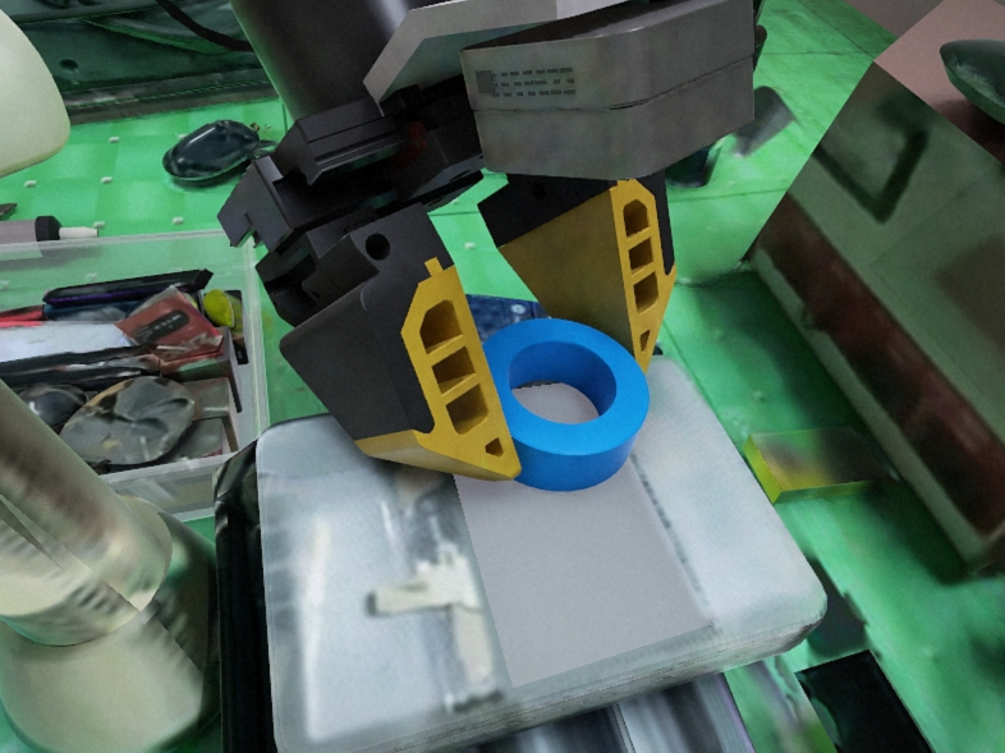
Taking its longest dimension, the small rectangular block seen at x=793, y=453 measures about six centimetres.
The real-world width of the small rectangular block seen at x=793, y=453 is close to three centimetres.
